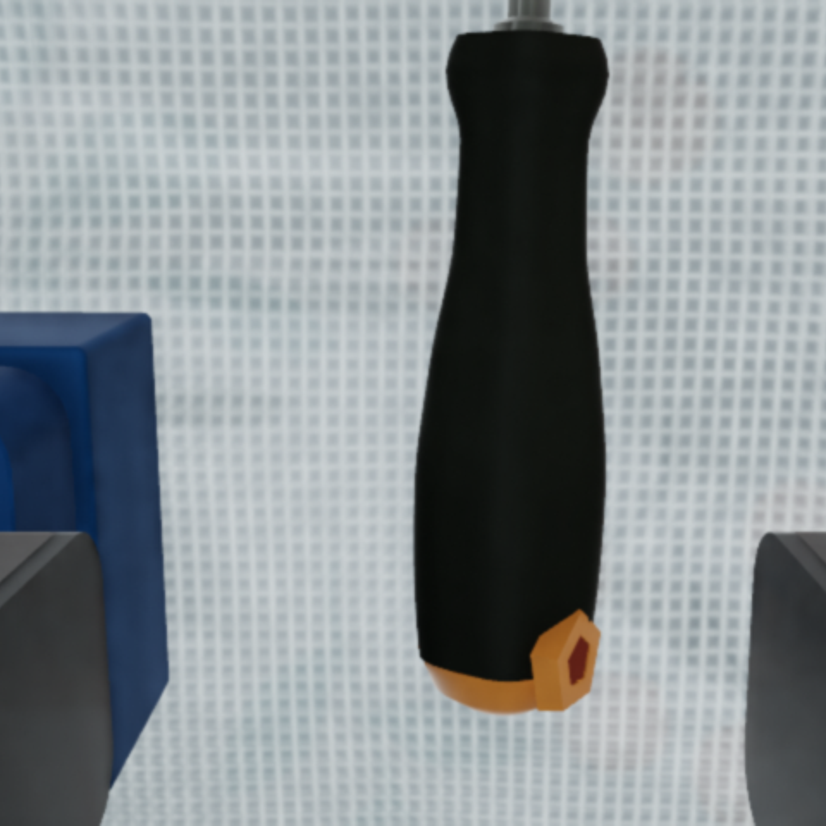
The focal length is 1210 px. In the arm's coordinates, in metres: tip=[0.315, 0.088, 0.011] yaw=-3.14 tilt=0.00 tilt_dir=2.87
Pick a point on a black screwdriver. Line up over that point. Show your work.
Black screwdriver: at (511, 558)
Going straight down, the gripper lands at: (438, 414)
Error right in the picture ~ 0.010 m
Error up in the picture ~ -0.019 m
Picture right, in the arm's axes = (cos(yaw), sin(yaw)) = (cos(-3.14), sin(-3.14)) = (-1.000, -0.002)
Picture up, in the arm's axes = (-sin(yaw), cos(yaw)) = (0.002, -1.000)
Move = error right * picture right + error up * picture up = 0.010 * (-1.000, -0.002) + (-0.019) * (0.002, -1.000) = (-0.010, 0.019) m
Target = tip + move = (0.315, 0.088) + (-0.010, 0.019) = (0.305, 0.107) m
Distance to move = sqrt((-0.010)**2 + 0.019**2) = 0.021 m
Already lined up (within 0.02 m)? 0.021 >= 0.02, so no
